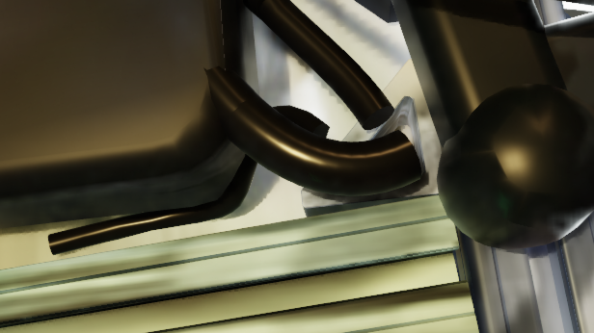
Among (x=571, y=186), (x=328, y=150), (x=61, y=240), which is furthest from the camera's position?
(x=61, y=240)

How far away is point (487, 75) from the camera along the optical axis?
145 mm

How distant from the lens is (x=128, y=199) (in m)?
0.185

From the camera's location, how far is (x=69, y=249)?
209 millimetres

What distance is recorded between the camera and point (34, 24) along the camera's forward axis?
17.5 centimetres

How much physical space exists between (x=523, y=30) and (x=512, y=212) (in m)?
0.042

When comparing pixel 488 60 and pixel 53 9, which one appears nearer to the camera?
pixel 488 60

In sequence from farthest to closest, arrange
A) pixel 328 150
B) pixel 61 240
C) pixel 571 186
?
pixel 61 240 → pixel 328 150 → pixel 571 186

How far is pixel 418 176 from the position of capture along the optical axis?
163 millimetres

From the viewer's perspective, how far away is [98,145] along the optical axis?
16.5cm

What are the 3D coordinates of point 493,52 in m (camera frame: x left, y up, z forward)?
(-0.044, 0.025, 0.146)

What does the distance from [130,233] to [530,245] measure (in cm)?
12.3

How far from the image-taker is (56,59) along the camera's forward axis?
0.172 meters

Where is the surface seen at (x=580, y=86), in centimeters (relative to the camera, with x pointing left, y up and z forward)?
(-6.2, 1.8, 14.5)

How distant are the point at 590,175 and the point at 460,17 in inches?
1.75

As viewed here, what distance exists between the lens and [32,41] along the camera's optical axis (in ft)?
0.569

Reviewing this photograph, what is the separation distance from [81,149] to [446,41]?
9.3cm

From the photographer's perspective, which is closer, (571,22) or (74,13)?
(571,22)

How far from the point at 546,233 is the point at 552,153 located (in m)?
0.018

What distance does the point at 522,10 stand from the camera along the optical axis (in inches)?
5.84

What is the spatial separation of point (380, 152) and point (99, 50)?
0.078 metres

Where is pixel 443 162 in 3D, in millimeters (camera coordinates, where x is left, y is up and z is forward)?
(-34, 1, 155)

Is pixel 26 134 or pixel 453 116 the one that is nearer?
pixel 453 116
